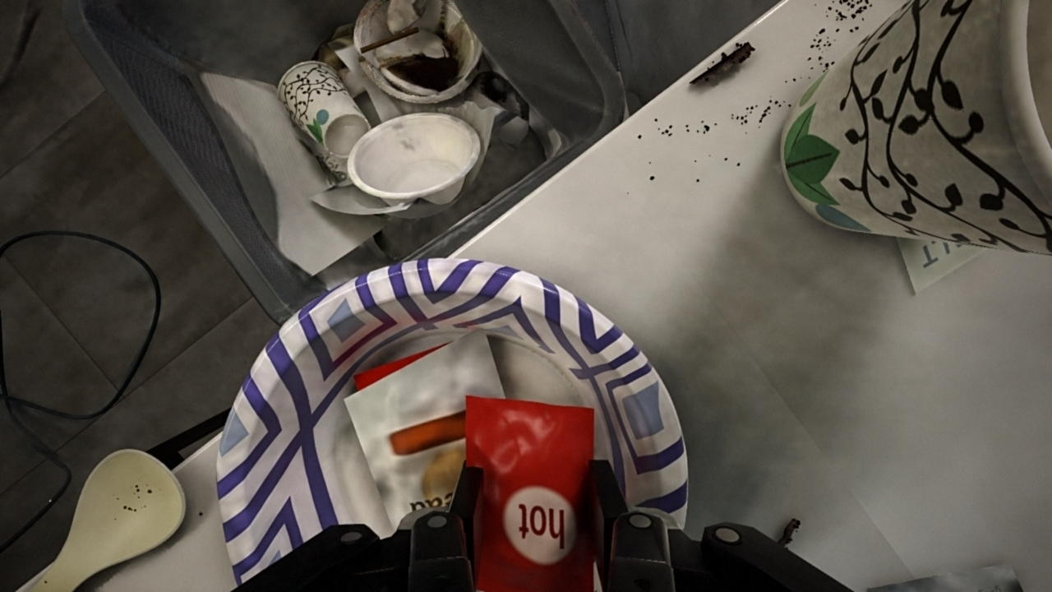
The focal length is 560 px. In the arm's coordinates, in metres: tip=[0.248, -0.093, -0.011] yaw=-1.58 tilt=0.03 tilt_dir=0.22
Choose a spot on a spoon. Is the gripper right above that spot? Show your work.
Spoon: at (101, 538)
Spot straight below the gripper: (534, 448)
Error right in the picture ≈ -0.161 m
Error up in the picture ≈ -0.033 m
Picture right, in the arm's axes = (cos(yaw), sin(yaw)) = (cos(-1.58), sin(-1.58)) = (-0.009, -1.000)
Picture up, in the arm's axes = (-sin(yaw), cos(yaw)) = (1.000, -0.009)
Move = error right × picture right + error up × picture up = -0.161 × (-0.009, -1.000) + (-0.033) × (1.000, -0.009) = (-0.032, 0.161) m
Target = tip + move = (0.248, -0.093) + (-0.032, 0.161) = (0.216, 0.068) m
Length of the move = √((-0.032)² + 0.161²) = 0.164 m
Lined up (within 0.02 m)? 0.164 ≥ 0.02, so no
